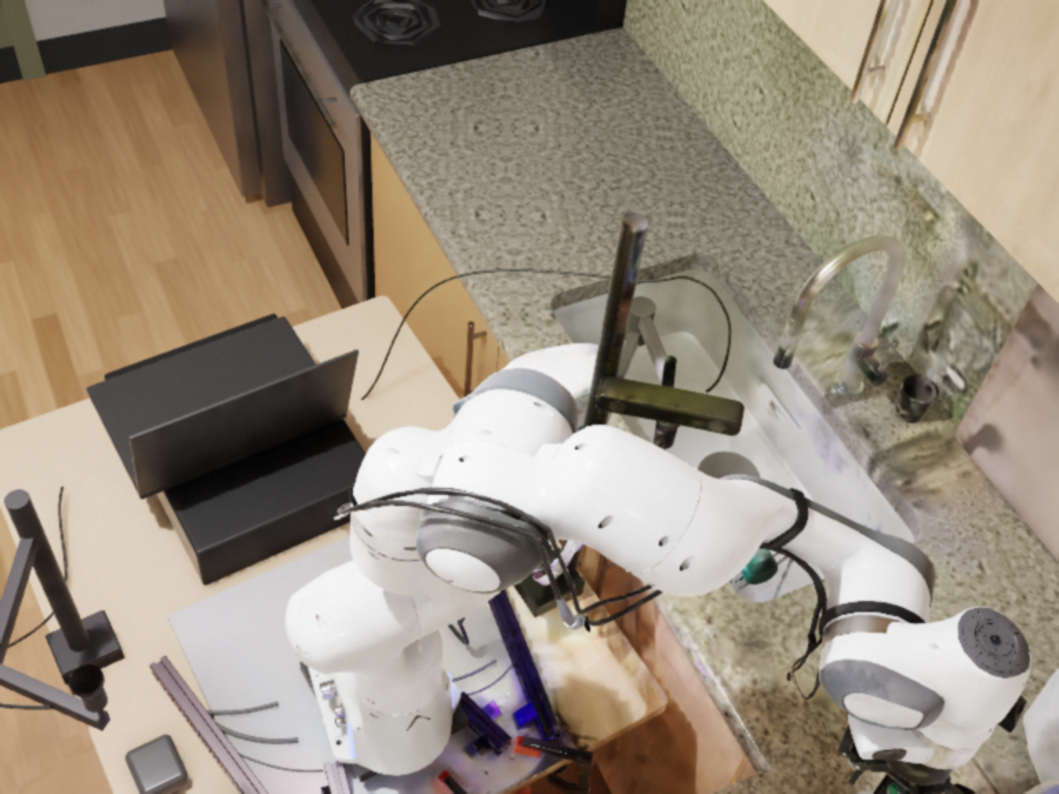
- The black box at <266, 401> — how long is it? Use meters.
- Best guess, 0.33 m.
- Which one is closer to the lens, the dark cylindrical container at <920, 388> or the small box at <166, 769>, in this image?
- It's the small box.
